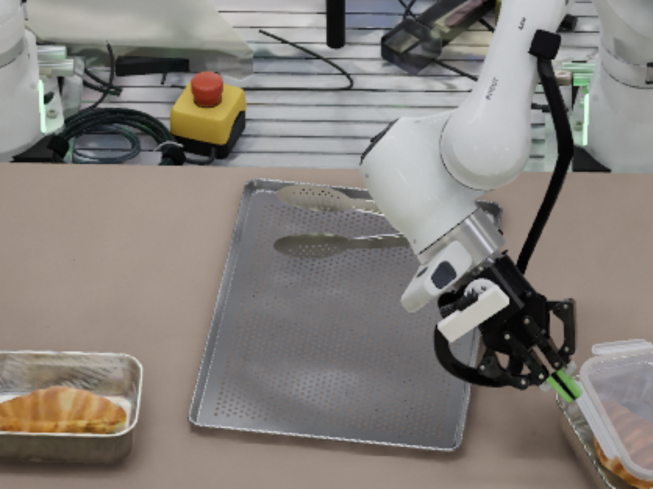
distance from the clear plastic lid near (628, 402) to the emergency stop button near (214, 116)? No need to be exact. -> 0.8 meters
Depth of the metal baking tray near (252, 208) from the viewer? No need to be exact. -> 4.6 meters
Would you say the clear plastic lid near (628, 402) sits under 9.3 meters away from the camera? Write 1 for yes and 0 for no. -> 1
